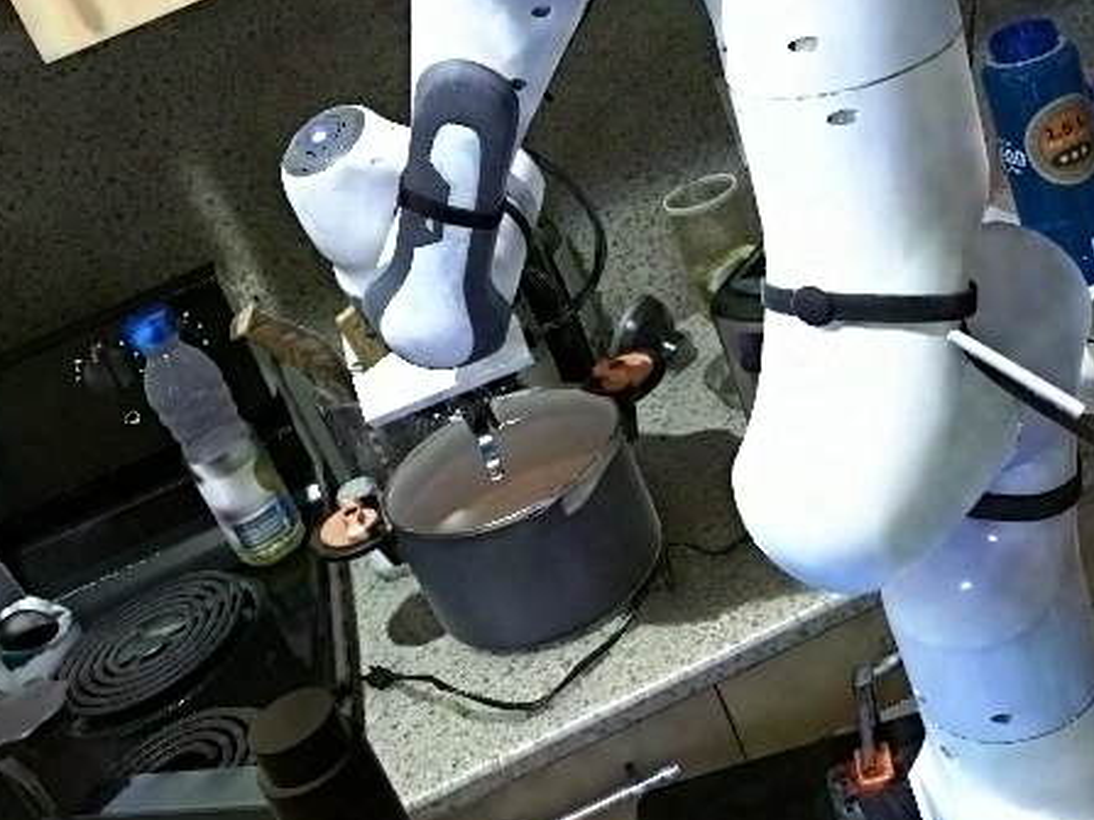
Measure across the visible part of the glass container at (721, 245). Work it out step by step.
Actual size ~ 8.9 cm
Opposite edges: (683, 259), (756, 234)
Size in pixels = sqrt((756 - 683)**2 + (259 - 234)**2) = 77 px
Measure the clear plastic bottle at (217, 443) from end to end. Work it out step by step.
Actual size ~ 25.0 cm
Opposite edges: (161, 345), (283, 558)
Size in pixels = sqrt((283 - 161)**2 + (558 - 345)**2) = 245 px
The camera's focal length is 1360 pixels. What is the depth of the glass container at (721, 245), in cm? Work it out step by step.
Distance from the camera = focal length * actual size / size in pixels = 1360 * 8.9 / 77 = 157.2 cm
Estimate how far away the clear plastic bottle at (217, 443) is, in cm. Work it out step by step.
Distance from the camera = focal length * actual size / size in pixels = 1360 * 25.0 / 245 = 138.8 cm
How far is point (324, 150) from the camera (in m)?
0.937
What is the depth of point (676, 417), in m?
1.459
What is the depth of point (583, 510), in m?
1.147
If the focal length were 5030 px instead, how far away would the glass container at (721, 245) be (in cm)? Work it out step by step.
Distance from the camera = focal length * actual size / size in pixels = 5030 * 8.9 / 77 = 581.4 cm
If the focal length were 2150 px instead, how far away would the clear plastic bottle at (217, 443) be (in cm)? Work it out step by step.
Distance from the camera = focal length * actual size / size in pixels = 2150 * 25.0 / 245 = 219.4 cm
